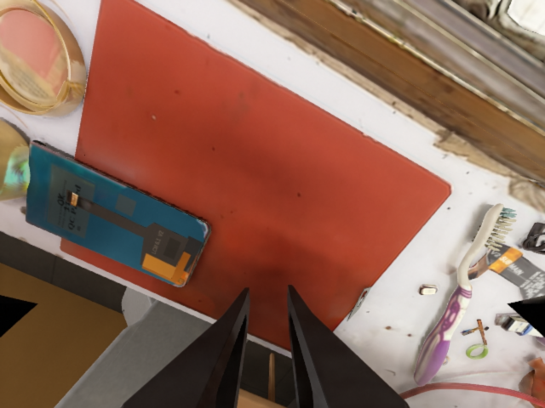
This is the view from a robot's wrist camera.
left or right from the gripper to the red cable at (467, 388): Right
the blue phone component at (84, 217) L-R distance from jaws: Left 5.6 inches
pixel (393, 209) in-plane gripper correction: Right 3.6 inches, up 1.9 inches
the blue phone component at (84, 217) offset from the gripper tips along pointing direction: 1.3 inches
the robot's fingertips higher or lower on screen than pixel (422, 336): Higher
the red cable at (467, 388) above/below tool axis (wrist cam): Down 4.7 inches
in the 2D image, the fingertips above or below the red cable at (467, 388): Above
